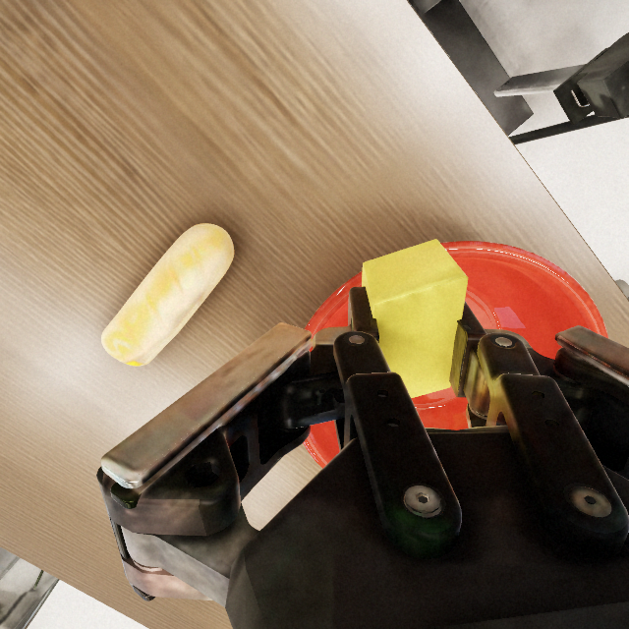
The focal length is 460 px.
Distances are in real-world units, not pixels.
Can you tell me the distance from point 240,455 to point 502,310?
0.658 feet

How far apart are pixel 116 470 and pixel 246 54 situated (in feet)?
0.662

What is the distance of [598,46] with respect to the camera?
31.11 inches

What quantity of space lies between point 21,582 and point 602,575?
70.90 inches

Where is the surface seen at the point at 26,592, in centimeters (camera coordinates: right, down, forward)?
(-88.6, 85.3, 142.0)

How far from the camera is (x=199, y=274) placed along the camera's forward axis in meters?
0.237

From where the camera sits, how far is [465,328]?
0.134 meters

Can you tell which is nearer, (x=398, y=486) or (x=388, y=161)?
(x=398, y=486)

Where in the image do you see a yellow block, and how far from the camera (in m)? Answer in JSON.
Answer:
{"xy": [411, 304], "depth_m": 0.137}

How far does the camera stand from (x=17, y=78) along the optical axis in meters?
0.219

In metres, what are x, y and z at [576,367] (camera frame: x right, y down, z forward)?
(0.064, 0.013, 0.113)

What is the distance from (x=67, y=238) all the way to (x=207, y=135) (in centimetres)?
9.7

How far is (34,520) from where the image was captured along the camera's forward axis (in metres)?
0.346

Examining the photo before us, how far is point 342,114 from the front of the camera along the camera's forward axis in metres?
0.225

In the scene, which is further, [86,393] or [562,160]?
[562,160]

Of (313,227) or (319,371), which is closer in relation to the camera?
(319,371)

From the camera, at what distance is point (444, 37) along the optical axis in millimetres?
720

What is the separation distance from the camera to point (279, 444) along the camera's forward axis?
11.9cm

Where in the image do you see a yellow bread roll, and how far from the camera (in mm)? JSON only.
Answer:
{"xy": [186, 274], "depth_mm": 236}
